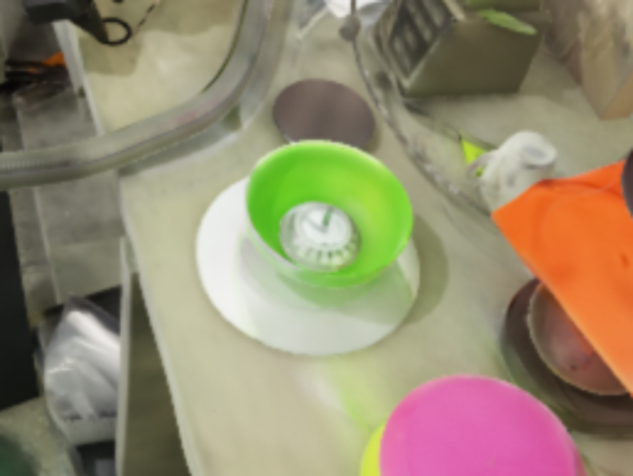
How far does the pink round dish near (x=442, y=447) lie from the point of view of this shot? Relative to the camera, the pink round dish near (x=442, y=447) sits at a depth of 72.9 cm.
how far away is the green bowl near (x=263, y=195) from the camera in this shot The distance from the camera to the green bowl near (x=263, y=195) is 87.6 cm.
The surface at (x=587, y=180) is how far from the camera? The surface at (x=587, y=180) has a depth from the camera of 84.1 cm.
Let me know the depth of the surface at (x=298, y=160). The scene depth at the surface at (x=298, y=160) is 89.3 cm.
How much farther from the viewer is the surface at (x=28, y=361) than the surface at (x=501, y=55)? The range offset of the surface at (x=28, y=361) beyond the surface at (x=501, y=55) is 62.9 cm.
